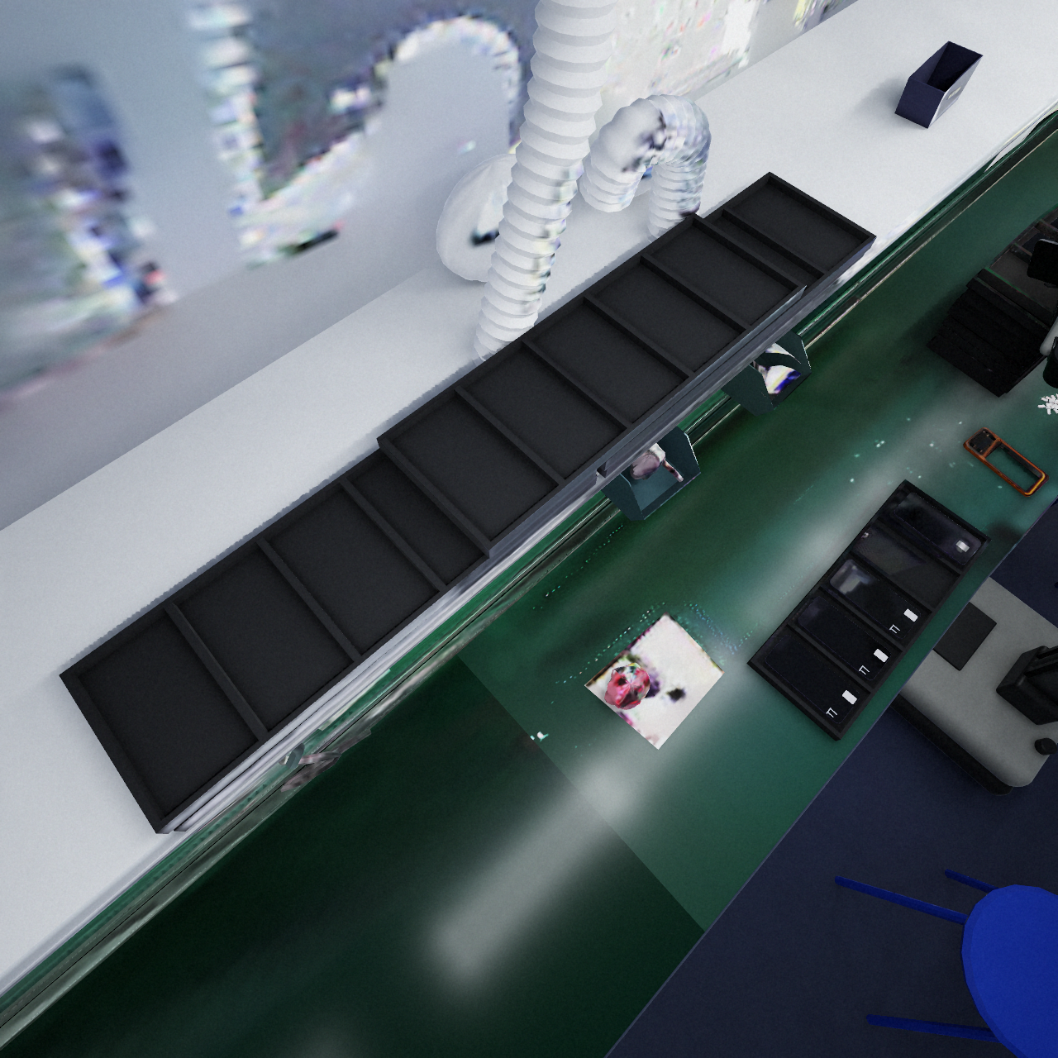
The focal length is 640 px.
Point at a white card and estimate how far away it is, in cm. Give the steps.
Pixel: (681, 671)
Edge pixels: (621, 717), (696, 642)
Span in the image = √((696 - 621)² + (717 - 642)²) = 106 px
Actual span ≈ 20.2 cm
Depth = focal length · actual span / span in the image = 640 · 20.2 / 106 = 122.0 cm
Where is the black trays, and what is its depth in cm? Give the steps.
Pixel: (370, 671)
Edge pixels: (178, 831), (596, 480)
Span in the image = √((596 - 178)² + (831 - 480)²) = 546 px
Actual span ≈ 54.5 cm
Depth = focal length · actual span / span in the image = 640 · 54.5 / 546 = 63.9 cm
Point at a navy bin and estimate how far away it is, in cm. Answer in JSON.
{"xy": [945, 73], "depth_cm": 109.7}
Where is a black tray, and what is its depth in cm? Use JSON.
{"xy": [174, 740], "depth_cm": 60.2}
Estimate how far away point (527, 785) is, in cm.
109.2
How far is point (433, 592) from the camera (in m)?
0.669
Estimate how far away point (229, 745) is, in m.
0.600
